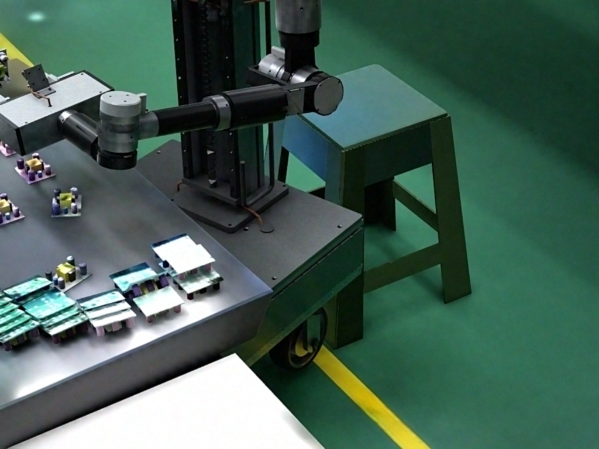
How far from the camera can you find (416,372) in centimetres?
280.6

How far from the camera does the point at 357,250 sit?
264.7 cm

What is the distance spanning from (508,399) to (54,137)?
1.291 meters

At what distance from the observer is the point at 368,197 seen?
321.7 centimetres

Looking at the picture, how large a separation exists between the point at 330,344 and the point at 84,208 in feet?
3.672

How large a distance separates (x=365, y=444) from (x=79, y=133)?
1.121m

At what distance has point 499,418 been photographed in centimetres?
268.7

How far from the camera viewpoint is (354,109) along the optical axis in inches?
109.77

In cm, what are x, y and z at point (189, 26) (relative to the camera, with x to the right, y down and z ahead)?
(-20.3, -36.7, 246.7)

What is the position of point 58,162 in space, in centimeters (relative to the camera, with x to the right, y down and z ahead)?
(-35.5, -9.1, 195.8)

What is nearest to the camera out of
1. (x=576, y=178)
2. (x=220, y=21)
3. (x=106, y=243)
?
(x=106, y=243)

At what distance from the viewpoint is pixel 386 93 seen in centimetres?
284.5

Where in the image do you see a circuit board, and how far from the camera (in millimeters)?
(148,287), 1666 millimeters

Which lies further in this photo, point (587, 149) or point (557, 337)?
point (587, 149)

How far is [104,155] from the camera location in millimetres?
1697

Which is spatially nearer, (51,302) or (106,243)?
(51,302)

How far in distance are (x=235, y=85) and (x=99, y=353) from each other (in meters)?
0.945

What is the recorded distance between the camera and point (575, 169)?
345.8 centimetres
